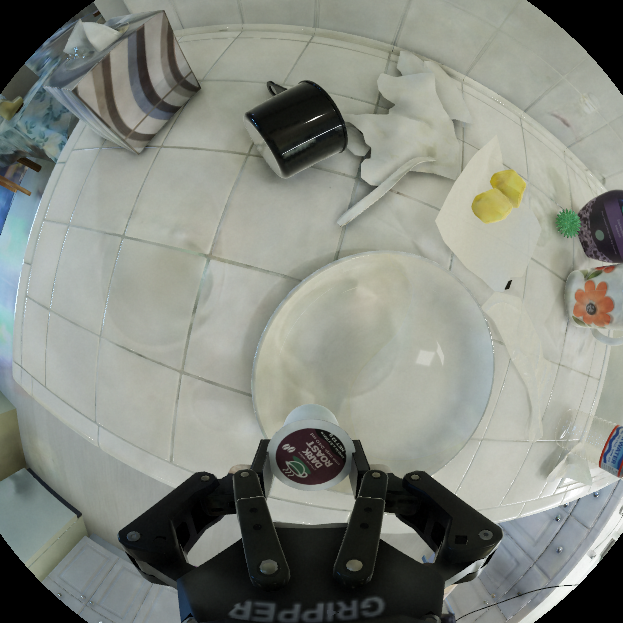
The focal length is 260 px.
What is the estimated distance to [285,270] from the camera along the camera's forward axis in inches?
8.92

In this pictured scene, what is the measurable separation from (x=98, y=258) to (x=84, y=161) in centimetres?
16.0

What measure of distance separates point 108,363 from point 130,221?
155 mm

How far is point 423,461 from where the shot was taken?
211mm

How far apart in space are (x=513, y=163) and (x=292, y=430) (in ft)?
1.29

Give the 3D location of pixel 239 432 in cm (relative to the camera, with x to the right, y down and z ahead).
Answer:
(-6.9, 11.5, 22.6)

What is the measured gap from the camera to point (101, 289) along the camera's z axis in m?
0.22

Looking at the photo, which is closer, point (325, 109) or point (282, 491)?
point (325, 109)

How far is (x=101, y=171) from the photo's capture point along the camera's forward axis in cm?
21.9

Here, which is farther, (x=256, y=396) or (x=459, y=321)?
(x=459, y=321)

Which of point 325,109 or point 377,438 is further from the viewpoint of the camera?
point 377,438

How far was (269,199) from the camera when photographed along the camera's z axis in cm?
22.6

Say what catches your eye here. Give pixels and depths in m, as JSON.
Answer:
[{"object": "clear water bottle", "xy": [577, 429], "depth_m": 0.196}, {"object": "small cup", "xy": [303, 455], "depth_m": 0.131}, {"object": "crumpled tissue", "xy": [430, 125], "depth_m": 0.210}, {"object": "striped box", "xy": [138, 99], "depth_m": 0.161}]

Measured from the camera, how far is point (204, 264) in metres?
0.23

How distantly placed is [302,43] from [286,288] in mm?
348

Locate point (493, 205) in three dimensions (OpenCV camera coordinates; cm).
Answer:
(18.2, -10.7, 20.4)

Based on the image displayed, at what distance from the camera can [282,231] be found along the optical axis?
0.23 metres

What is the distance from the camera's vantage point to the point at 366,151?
8.82 inches
